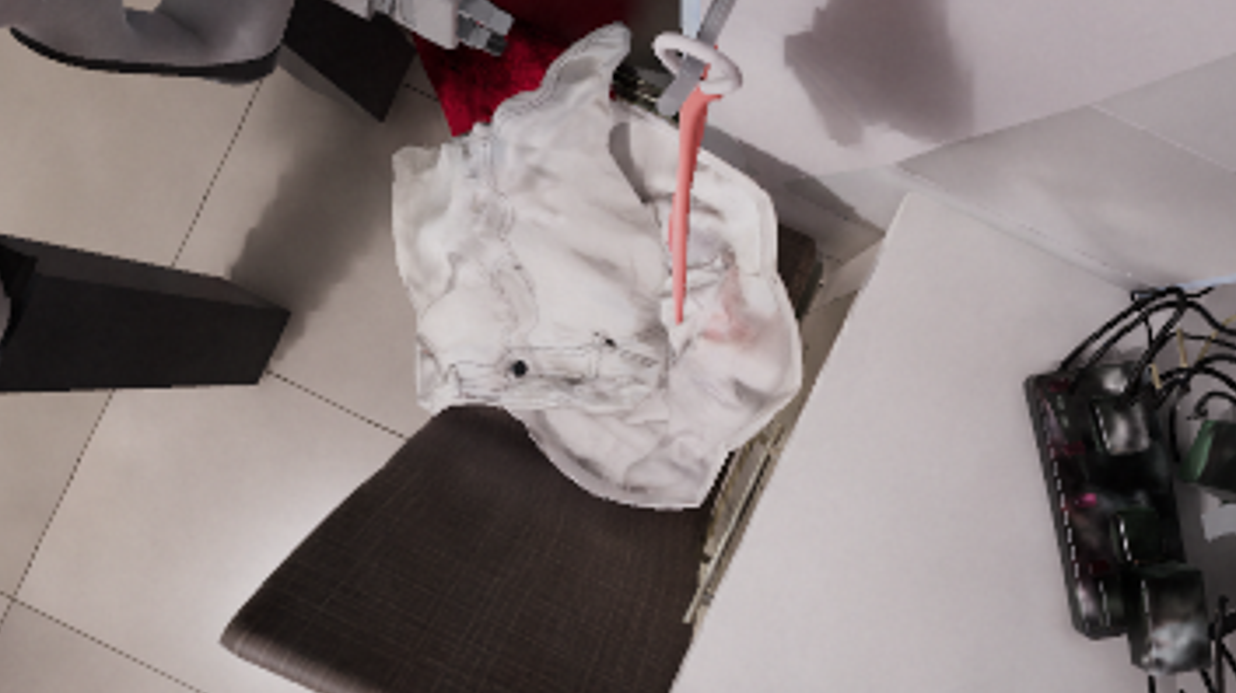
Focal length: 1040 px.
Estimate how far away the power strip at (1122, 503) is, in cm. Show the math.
Real span ≈ 26.0 cm
Edges: (1103, 364), (1145, 671)
Span in pixels = √((1145 − 1103)² + (671 − 364)²) = 310 px
Distance = focal length × real span / span in pixels = 1040 × 26.0 / 310 = 87.2 cm
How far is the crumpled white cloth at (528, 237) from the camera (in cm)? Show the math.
Real span ≈ 30.6 cm
Edges: (508, 98), (554, 409)
Span in pixels = √((554 − 508)² + (409 − 98)²) = 314 px
Distance = focal length × real span / span in pixels = 1040 × 30.6 / 314 = 101.4 cm
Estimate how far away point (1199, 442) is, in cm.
90.9
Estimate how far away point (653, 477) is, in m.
1.12
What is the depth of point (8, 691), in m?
1.80
